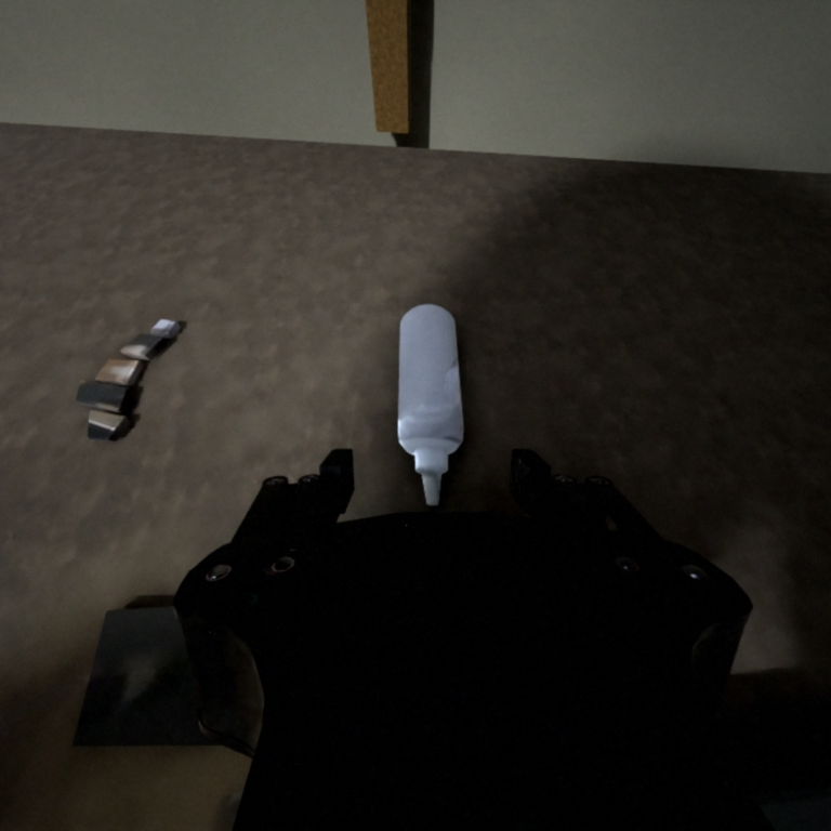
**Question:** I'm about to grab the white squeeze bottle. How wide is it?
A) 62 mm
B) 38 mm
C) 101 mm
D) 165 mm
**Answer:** B

